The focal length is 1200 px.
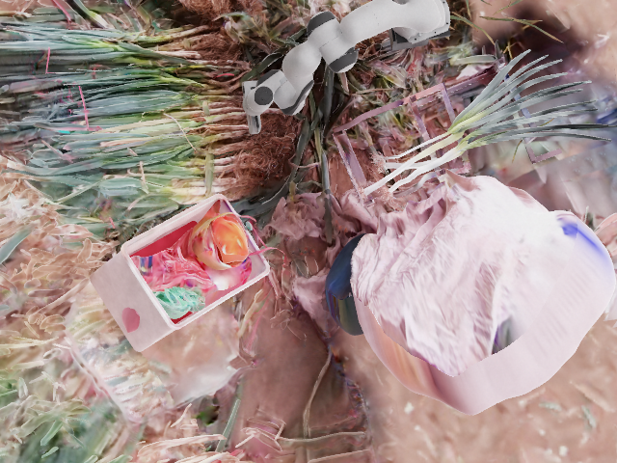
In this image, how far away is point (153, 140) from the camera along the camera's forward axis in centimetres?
458.7

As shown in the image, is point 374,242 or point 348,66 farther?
point 374,242

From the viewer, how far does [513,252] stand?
13.899ft

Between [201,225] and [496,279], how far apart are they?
1102mm

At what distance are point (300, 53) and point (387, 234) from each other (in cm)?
81.0

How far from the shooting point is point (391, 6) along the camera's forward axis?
4082 mm

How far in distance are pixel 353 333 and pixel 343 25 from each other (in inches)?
46.39

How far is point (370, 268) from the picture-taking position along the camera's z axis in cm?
442.8

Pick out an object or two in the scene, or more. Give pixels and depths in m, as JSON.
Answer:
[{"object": "rack", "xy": [349, 157], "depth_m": 4.544}, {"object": "long green onion", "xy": [430, 149], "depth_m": 4.485}, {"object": "pale sackcloth", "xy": [469, 344], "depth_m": 4.230}, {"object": "white plastic basket", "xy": [121, 292], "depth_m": 4.263}]

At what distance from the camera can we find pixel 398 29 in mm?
4467

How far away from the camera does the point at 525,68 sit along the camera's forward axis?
175.44 inches

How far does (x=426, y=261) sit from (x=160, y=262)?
37.86 inches

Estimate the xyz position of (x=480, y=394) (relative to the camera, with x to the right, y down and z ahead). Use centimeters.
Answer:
(61.1, 58.1, 426.8)

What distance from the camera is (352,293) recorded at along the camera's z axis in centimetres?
441.4

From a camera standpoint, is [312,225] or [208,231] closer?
[208,231]

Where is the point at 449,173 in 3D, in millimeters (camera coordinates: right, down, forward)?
(520, -215, 4429)

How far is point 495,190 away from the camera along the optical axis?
4.378 m

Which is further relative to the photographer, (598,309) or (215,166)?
(215,166)
